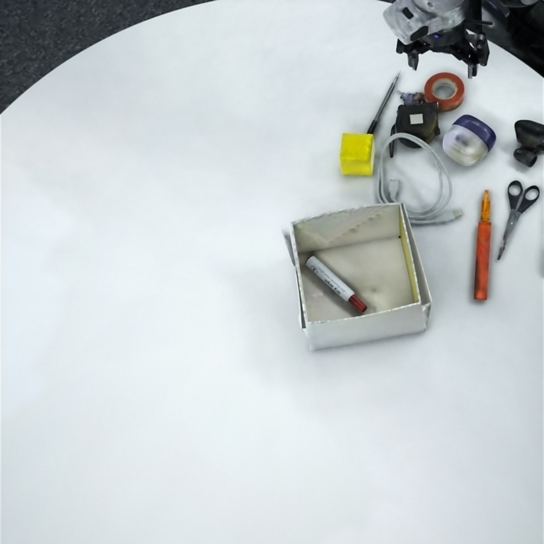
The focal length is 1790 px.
- Tell me the distance from the viewpoint to the coiled white cable seen at [409, 137]. Report lengths in metres.
- 2.87 m.
- how far away is the red tape roll seen at [434, 81] from the camera in this shot
Report lengths in metres.
- 2.95 m.
- Give the depth of point [273, 213] relative to the camera. Report lengths in metres.
- 2.89 m.
- For the log: distance between the coiled white cable seen at [409, 137] and the red tape roll seen at [434, 81] in metres?
- 0.14 m.
- From where this photo was taken, how far away is the scissors seen at [523, 203] in metres?
- 2.84 m.
